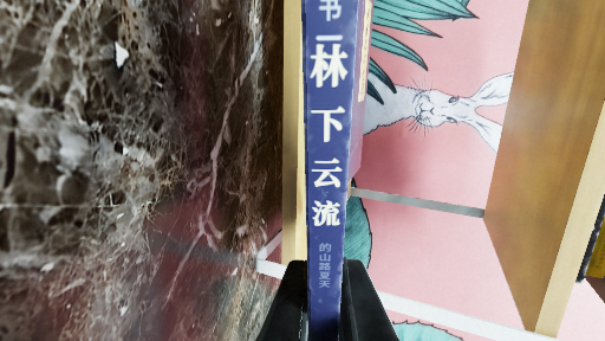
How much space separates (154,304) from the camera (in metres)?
0.160

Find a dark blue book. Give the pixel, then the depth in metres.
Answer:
[334, 117], 0.048 metres

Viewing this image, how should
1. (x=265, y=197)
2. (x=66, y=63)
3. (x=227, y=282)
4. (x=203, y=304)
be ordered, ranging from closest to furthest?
(x=66, y=63)
(x=203, y=304)
(x=227, y=282)
(x=265, y=197)

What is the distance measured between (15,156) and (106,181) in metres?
0.032

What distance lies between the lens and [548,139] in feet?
0.690

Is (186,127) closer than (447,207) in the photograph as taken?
Yes

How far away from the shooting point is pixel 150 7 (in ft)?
0.443

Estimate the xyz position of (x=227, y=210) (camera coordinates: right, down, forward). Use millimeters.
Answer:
(-51, 27, 212)

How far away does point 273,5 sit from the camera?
0.235m

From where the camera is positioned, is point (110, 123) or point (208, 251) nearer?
point (110, 123)

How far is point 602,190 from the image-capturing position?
16.1cm

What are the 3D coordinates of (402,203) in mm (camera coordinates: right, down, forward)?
(129, 42, 403)

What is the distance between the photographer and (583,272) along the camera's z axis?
19.2 cm

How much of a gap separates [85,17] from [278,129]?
0.171 meters

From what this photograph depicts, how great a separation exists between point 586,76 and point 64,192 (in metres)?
0.254

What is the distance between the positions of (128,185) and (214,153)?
2.41 inches

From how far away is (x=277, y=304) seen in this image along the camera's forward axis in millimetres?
77

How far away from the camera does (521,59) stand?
0.979 ft
